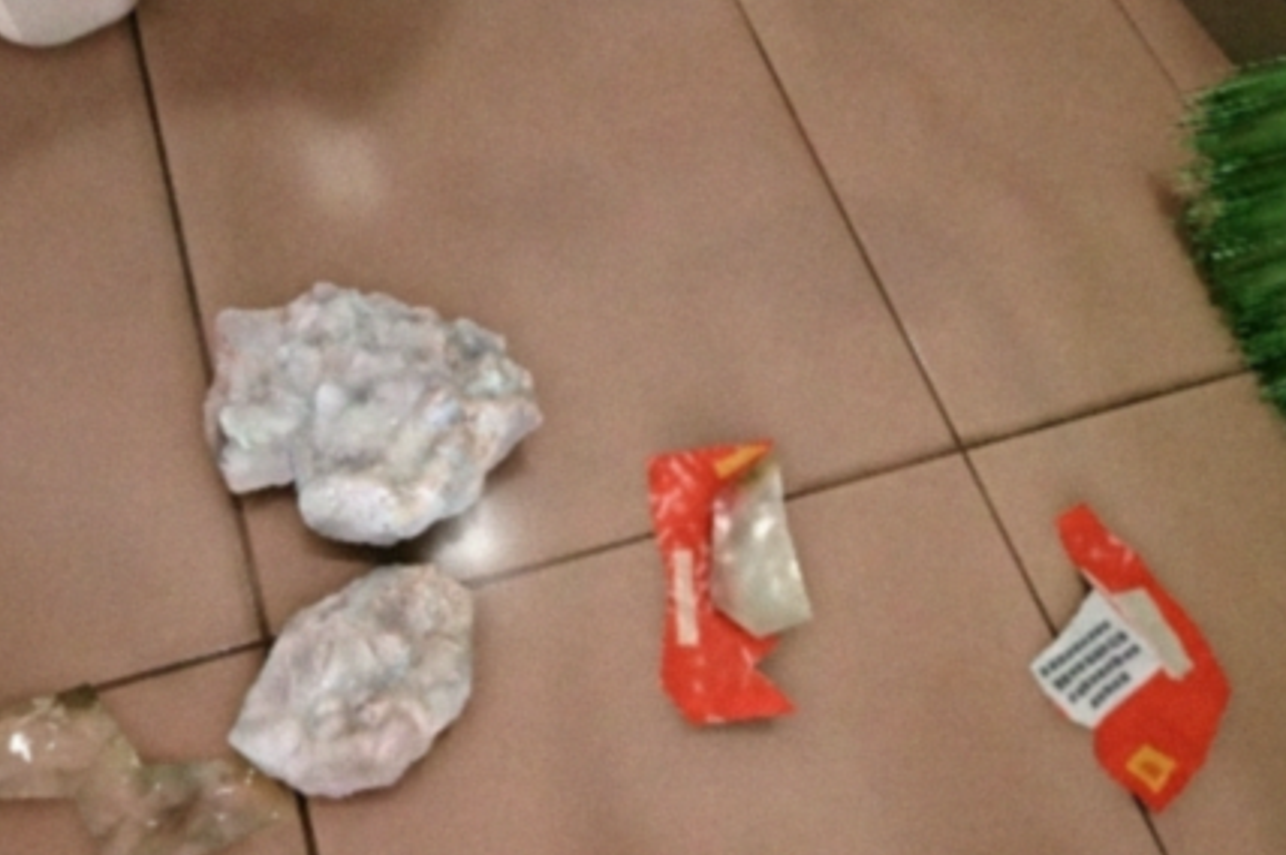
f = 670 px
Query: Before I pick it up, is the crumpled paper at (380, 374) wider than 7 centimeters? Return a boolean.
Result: true
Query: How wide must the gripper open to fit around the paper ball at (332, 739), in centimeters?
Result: 5.8
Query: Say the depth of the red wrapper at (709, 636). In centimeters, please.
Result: 24.6
